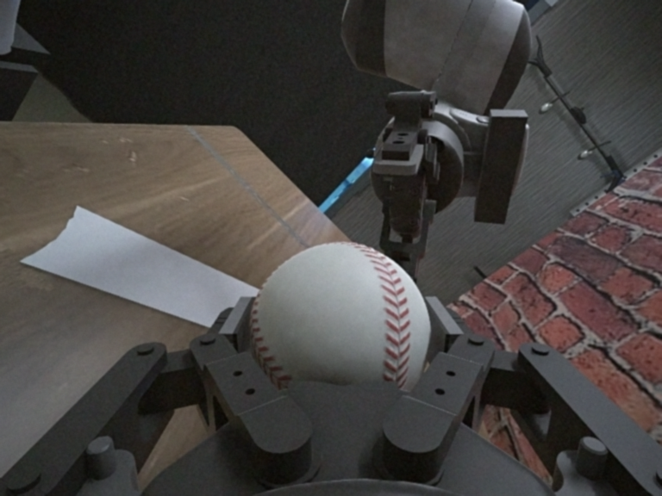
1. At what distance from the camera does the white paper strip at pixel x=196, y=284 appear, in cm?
I'd estimate 34.2 cm.
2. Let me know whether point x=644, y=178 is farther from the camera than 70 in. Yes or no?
no
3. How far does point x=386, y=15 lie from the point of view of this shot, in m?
I'd say 0.331 m.
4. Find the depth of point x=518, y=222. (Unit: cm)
About 190.3 cm from the camera.
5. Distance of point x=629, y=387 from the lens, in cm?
Estimated at 51.1 cm.
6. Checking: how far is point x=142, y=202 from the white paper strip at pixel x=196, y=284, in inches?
It comes to 4.2 in.
